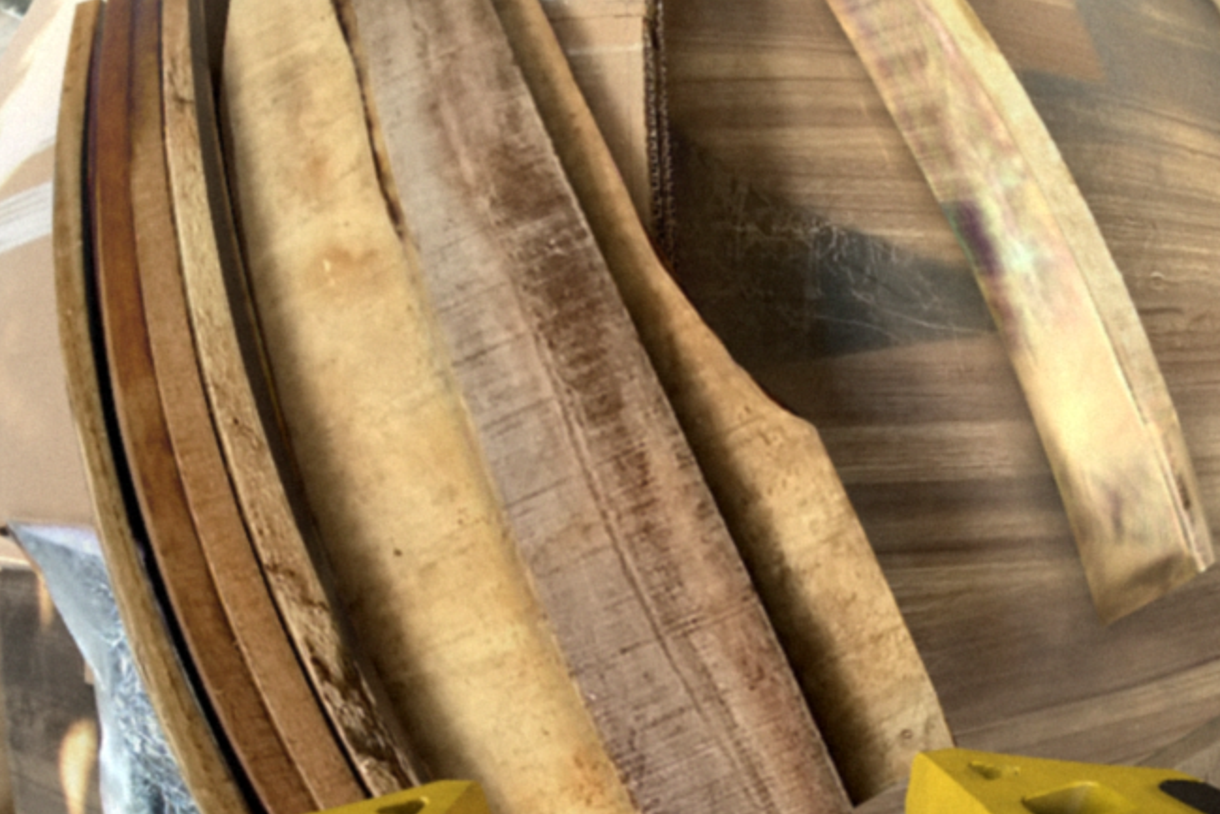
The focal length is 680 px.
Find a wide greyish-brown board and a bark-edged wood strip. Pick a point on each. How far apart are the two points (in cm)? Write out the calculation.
Wide greyish-brown board: pixel (670, 735), depth ≈ 22.0 cm
Bark-edged wood strip: pixel (329, 630), depth ≈ 21.4 cm
Gap in the image plane ≈ 12.7 cm
Depth gap = 22.0 − 21.4 = 0.6 cm
Straight-line distance = √(gap in the image plane² + depth gap²) = √(12.7² + 0.6²) = 12.7 cm
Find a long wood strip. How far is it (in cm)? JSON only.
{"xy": [1051, 344], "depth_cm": 34.8}
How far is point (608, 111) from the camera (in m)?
0.31
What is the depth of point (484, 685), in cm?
23.7
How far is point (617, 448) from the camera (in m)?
0.24
